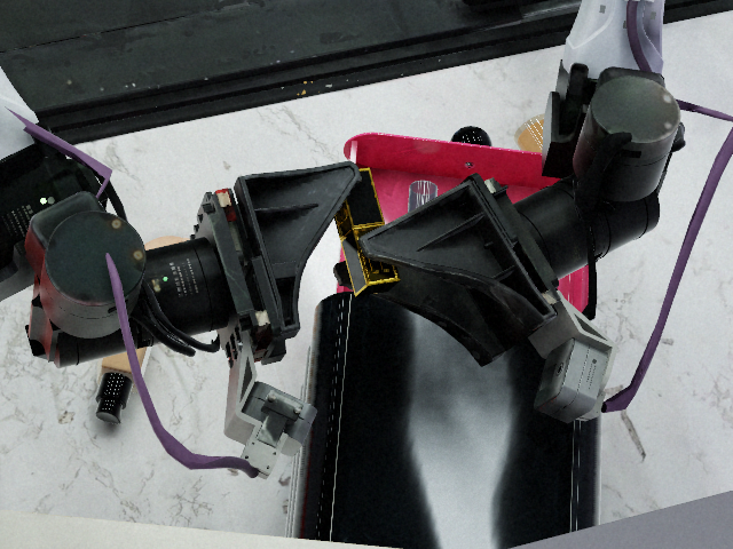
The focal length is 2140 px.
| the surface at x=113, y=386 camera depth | 1.5 m. |
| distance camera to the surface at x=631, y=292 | 1.7 m. |
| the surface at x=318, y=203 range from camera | 1.3 m. |
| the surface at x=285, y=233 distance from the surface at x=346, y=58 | 0.5 m. |
